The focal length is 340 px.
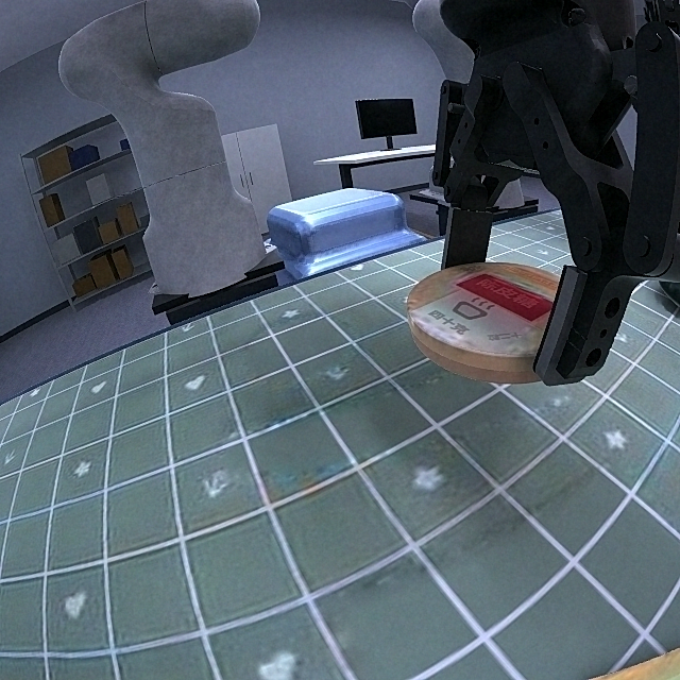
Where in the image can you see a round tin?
(512, 311)

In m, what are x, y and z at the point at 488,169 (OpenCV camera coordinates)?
(0.065, -0.075, 0.128)

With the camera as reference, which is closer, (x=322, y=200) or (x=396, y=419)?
(x=396, y=419)

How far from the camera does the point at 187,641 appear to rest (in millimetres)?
90

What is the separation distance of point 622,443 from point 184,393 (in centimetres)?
27.9

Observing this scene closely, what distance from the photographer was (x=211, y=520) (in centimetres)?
14.2

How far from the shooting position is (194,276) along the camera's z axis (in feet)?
1.204

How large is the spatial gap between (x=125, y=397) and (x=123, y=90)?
0.318 metres

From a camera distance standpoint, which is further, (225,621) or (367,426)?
(367,426)

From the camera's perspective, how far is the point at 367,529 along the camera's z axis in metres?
0.130

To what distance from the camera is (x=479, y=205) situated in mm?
149

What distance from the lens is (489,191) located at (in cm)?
14.5

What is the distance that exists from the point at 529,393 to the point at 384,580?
13.1 centimetres

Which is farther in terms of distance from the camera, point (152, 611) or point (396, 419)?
point (396, 419)

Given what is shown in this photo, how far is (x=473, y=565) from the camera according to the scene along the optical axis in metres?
0.107

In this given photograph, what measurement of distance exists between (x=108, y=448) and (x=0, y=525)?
4.49 inches

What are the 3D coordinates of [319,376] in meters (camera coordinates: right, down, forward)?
(-0.014, 0.024, 0.223)

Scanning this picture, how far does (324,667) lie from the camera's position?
0.082 m
